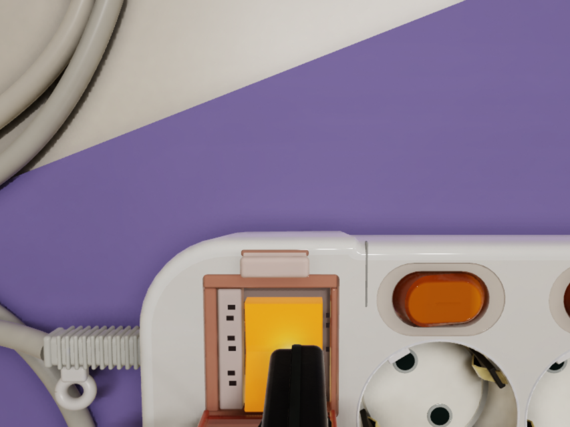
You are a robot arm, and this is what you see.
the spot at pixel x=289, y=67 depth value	6.3 in
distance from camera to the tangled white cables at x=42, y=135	6.2 in
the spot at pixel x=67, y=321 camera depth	6.7 in
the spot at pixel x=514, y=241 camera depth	4.9 in
